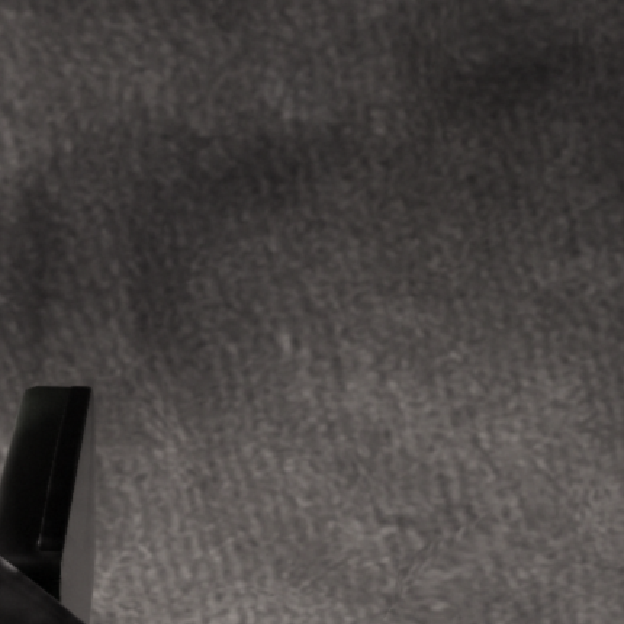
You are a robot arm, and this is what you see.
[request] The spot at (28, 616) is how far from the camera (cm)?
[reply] I'd estimate 10.8 cm.
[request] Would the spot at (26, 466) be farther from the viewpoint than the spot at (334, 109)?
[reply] No.
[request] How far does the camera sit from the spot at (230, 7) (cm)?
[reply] Estimated at 16.4 cm.
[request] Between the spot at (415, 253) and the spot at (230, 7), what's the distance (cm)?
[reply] Best guess: 3.4 cm.
